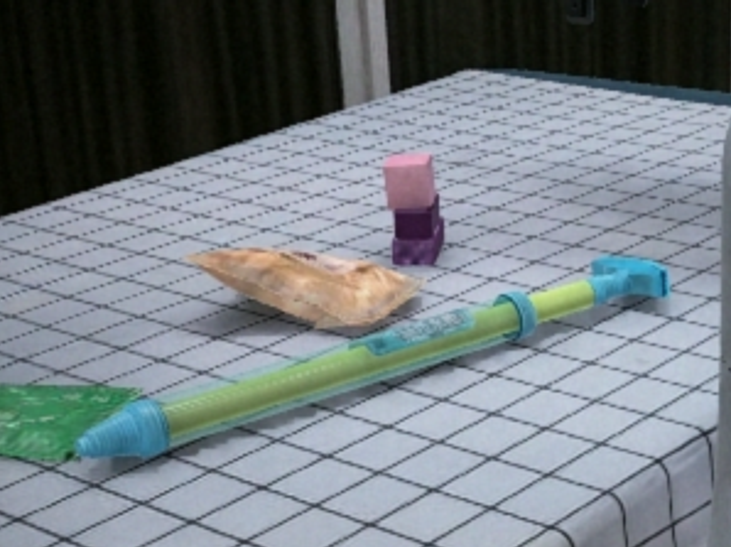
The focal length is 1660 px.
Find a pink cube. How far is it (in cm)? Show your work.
Location: (418, 177)
Edge pixels: (407, 154), (411, 208)
Span in pixels = sqrt((411 - 407)^2 + (208 - 154)^2) = 54 px
Actual span: about 3.9 cm
Distance = focal length * actual span / span in pixels = 1660 * 3.9 / 54 = 119.9 cm
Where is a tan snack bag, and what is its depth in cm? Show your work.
Location: (293, 288)
Edge pixels: (203, 271), (399, 304)
Span in pixels = sqrt((399 - 203)^2 + (304 - 271)^2) = 199 px
Actual span: about 12.8 cm
Distance = focal length * actual span / span in pixels = 1660 * 12.8 / 199 = 106.8 cm
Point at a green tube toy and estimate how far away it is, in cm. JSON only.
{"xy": [327, 369], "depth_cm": 95.4}
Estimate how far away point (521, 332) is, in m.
1.044
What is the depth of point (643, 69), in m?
1.997
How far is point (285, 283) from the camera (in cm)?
107.6
